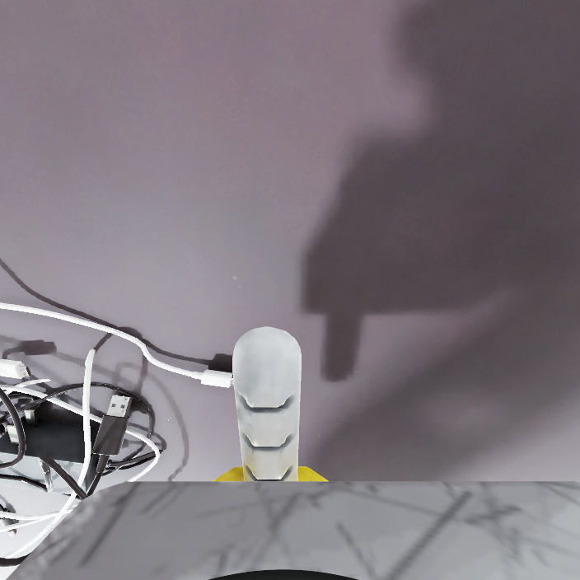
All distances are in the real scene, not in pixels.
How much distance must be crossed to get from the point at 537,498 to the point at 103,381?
0.22 m

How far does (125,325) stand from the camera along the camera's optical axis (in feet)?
0.53

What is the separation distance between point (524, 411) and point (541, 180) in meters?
0.16

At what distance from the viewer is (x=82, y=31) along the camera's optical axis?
106 millimetres

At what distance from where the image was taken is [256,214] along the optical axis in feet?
0.45

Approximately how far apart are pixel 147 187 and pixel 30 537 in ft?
1.19

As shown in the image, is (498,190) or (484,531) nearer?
(484,531)

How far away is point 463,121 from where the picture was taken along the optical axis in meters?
0.12

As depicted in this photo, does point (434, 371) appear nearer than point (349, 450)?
Yes

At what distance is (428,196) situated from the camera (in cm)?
13.5

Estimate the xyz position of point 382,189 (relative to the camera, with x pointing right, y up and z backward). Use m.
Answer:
(0.044, 0.048, -0.133)

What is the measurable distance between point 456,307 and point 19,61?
0.24 m

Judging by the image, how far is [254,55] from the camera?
4.35 inches

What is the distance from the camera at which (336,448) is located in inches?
8.33

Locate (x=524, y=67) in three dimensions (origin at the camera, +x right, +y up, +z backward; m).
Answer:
(0.095, 0.090, -0.114)

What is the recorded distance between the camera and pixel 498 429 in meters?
0.21

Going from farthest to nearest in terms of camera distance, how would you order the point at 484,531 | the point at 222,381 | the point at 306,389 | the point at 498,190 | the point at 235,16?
the point at 306,389 → the point at 222,381 → the point at 498,190 → the point at 235,16 → the point at 484,531
